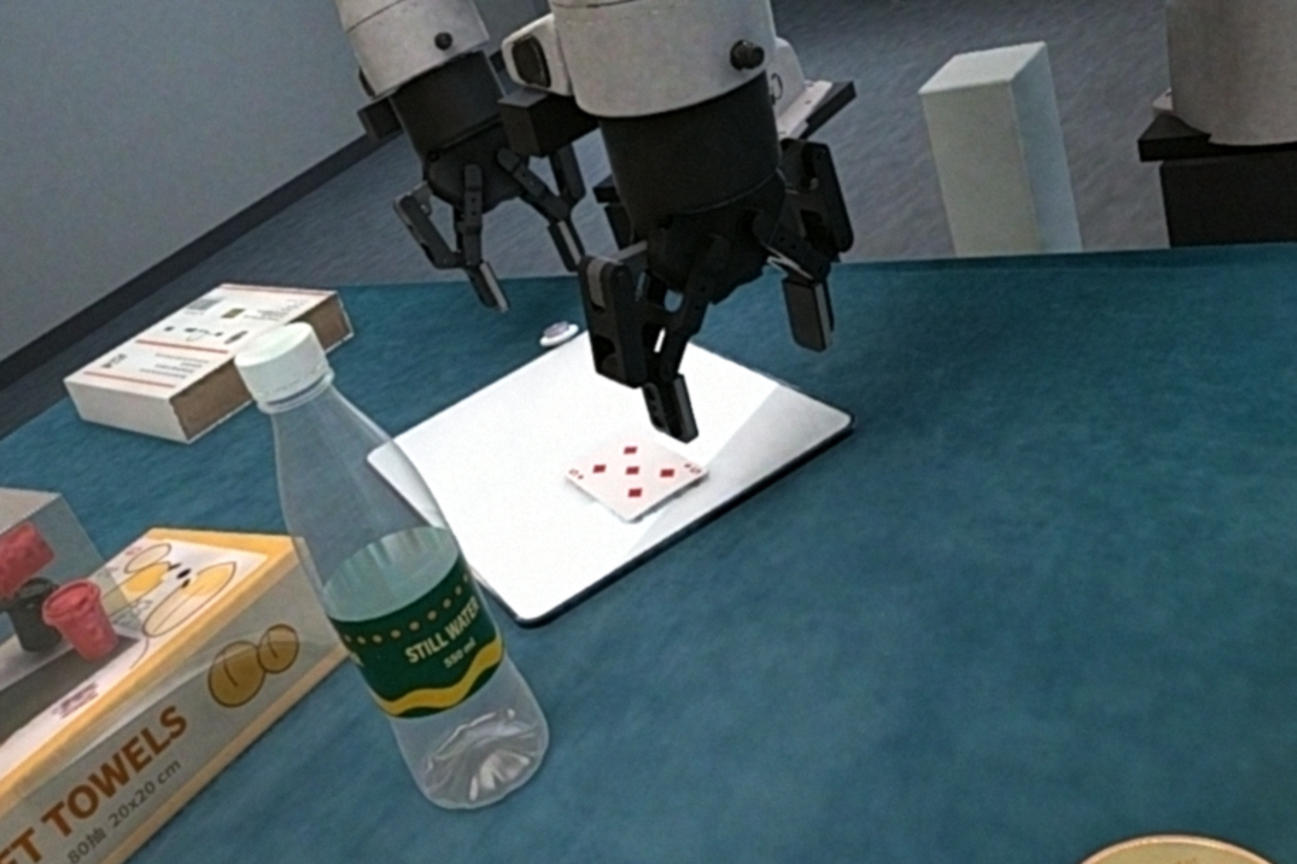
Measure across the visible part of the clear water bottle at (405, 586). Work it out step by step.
Physical size ≈ 6.0 cm
Edge pixels: (331, 624), (465, 557)
Size in pixels = sqrt((465 - 331)^2 + (624 - 557)^2) = 150 px
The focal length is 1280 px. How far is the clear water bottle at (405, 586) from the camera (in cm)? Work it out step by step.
Distance = focal length * physical size / size in pixels = 1280 * 6.0 / 150 = 51.2 cm
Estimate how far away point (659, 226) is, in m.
0.560
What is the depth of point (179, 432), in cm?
105.3
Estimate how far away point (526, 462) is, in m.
0.801
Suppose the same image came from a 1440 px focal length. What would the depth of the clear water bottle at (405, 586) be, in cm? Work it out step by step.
Distance = focal length * physical size / size in pixels = 1440 * 6.0 / 150 = 57.6 cm
